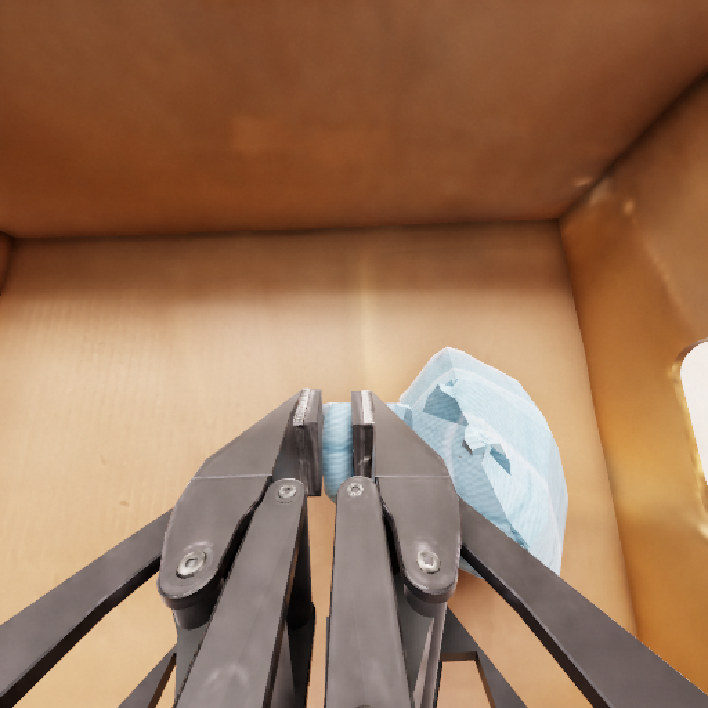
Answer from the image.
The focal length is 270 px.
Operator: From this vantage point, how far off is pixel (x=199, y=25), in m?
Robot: 0.079 metres.
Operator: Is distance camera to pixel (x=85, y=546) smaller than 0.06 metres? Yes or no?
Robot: No.
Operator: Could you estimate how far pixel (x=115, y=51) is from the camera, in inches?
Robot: 3.3 inches.
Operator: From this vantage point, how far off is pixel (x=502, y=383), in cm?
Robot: 10.1 centimetres.
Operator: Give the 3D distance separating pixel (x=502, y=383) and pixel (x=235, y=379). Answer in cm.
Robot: 13.1 centimetres.
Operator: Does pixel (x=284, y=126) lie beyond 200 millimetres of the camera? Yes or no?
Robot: No.
